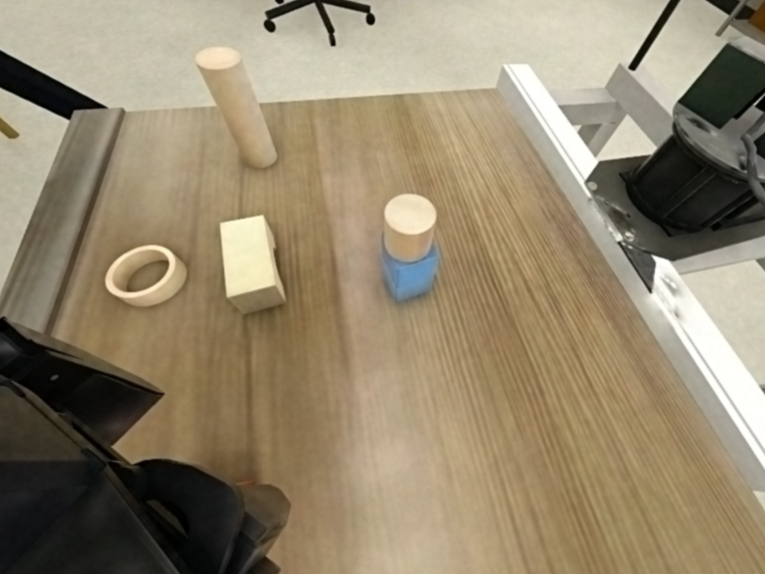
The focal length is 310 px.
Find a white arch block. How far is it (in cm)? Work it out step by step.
Location: (247, 237)
Endpoints: (241, 219), (258, 310)
Apparent span = sqrt((258 - 241)^2 + (310 - 219)^2) = 93 px
Actual span ≈ 6.6 cm
Distance from the camera = focal length * actual span / apparent span = 310 * 6.6 / 93 = 22.0 cm
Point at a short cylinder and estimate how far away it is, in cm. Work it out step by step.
Location: (407, 229)
Endpoints: (410, 194), (410, 261)
Apparent span = 261 - 194 = 67 px
Actual span ≈ 3.9 cm
Distance from the camera = focal length * actual span / apparent span = 310 * 3.9 / 67 = 18.0 cm
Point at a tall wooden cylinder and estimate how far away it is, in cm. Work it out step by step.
Location: (222, 73)
Endpoints: (221, 114), (256, 98)
Apparent span = sqrt((256 - 221)^2 + (114 - 98)^2) = 38 px
Actual span ≈ 2.9 cm
Distance from the camera = focal length * actual span / apparent span = 310 * 2.9 / 38 = 23.7 cm
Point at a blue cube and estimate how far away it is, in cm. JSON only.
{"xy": [403, 290], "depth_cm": 22.2}
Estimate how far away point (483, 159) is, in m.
0.33
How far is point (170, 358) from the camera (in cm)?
19.8
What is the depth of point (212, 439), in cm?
17.8
